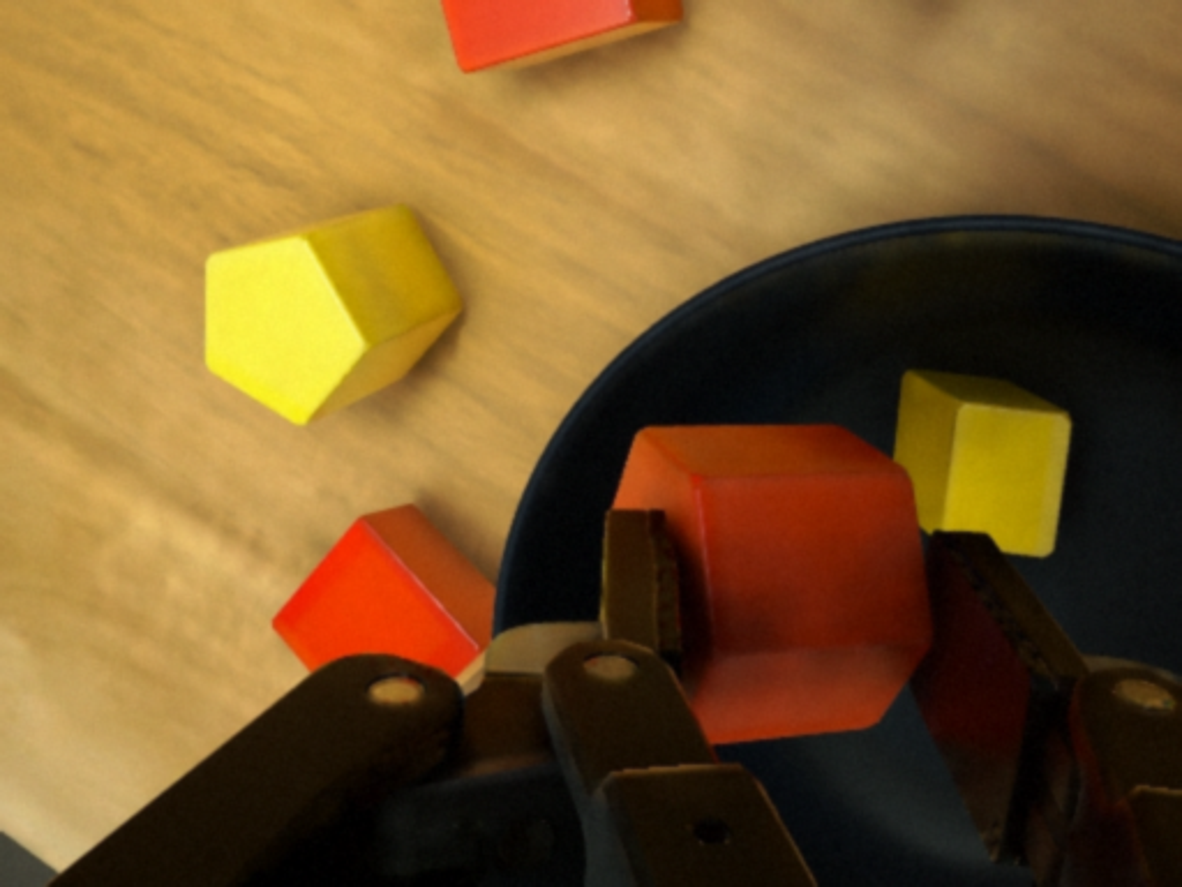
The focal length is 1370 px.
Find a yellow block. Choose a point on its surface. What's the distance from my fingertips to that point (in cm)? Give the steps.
Where the fingertips would meet: pixel (789, 594), depth ~ 16.8 cm
Yellow block: pixel (294, 356), depth ~ 27.6 cm
Ahead = object depth - fingertip depth = 27.6 - 16.8 = 10.8 cm
Right of the fingertips ~ -8.4 cm
Down from the fingertips ~ -3.6 cm
Straight-line distance = sqrt(ahead**2 + right**2 + down**2) = sqrt(10.8**2 + (-8.4)**2 + (-3.6)**2) = 14.1 cm
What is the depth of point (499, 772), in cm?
11.4
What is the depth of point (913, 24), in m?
0.251
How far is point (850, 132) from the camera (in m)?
0.261
